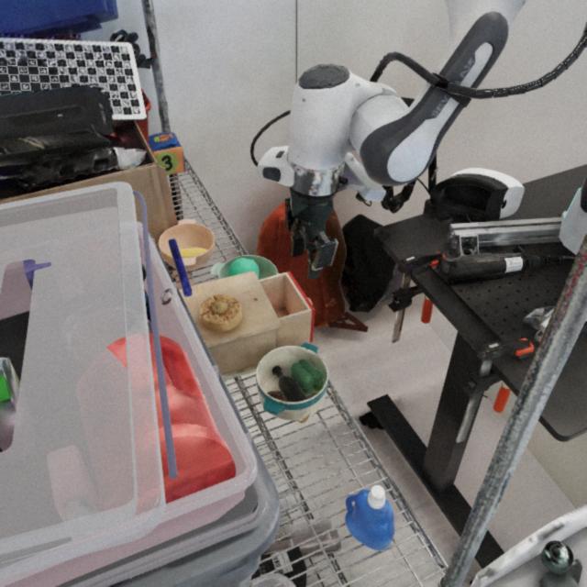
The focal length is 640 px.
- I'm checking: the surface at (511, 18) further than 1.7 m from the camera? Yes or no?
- No.
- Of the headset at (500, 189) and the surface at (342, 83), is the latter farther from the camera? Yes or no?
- No.
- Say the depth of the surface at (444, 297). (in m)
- 1.26 m.
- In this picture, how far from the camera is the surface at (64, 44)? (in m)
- 1.39 m.
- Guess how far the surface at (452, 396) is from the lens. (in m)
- It's roughly 1.47 m from the lens.
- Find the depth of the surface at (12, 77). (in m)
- Its depth is about 1.33 m.
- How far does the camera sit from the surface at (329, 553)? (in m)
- I'd estimate 1.54 m.
